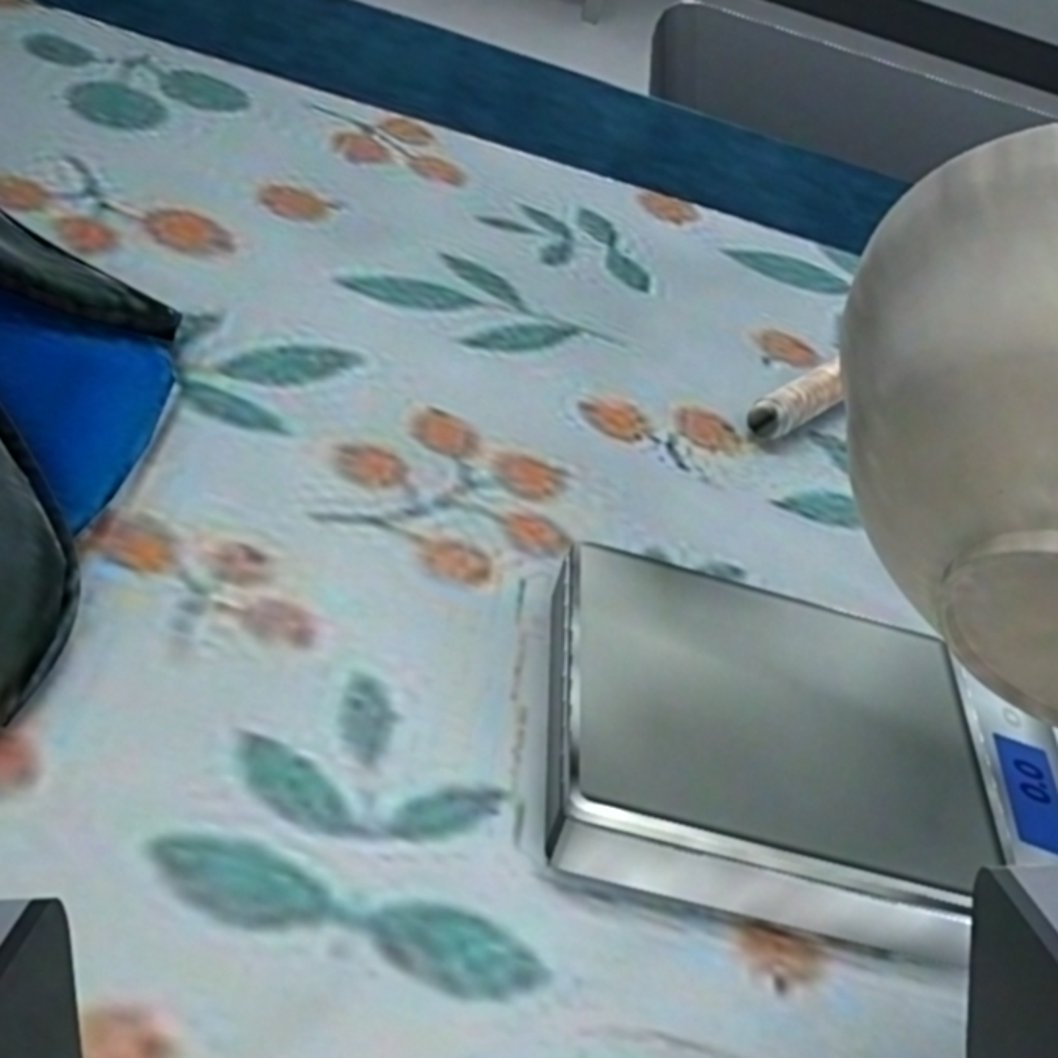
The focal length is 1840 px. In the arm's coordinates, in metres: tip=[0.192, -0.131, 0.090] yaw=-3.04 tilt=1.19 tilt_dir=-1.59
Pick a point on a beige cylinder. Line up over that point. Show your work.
Beige cylinder: at (786, 405)
Where the gripper would land: below the picture
Offset right in the picture ~ 0.125 m
Offset up in the picture ~ 0.377 m
Picture right, in the arm's axes = (cos(yaw), sin(yaw)) = (cos(-3.04), sin(-3.04)) = (-0.995, -0.101)
Picture up, in the arm's axes = (-sin(yaw), cos(yaw)) = (0.101, -0.995)
Move = offset right * picture right + offset up * picture up = 0.125 * (-0.995, -0.101) + 0.377 * (0.101, -0.995) = (-0.086, -0.388) m
Goal = tip + move = (0.192, -0.131) + (-0.086, -0.388) = (0.106, -0.519) m
Distance to move = sqrt((-0.086)**2 + (-0.388)**2) = 0.397 m
Lined up to begin with (within 0.02 m)? 0.397 >= 0.02, so no
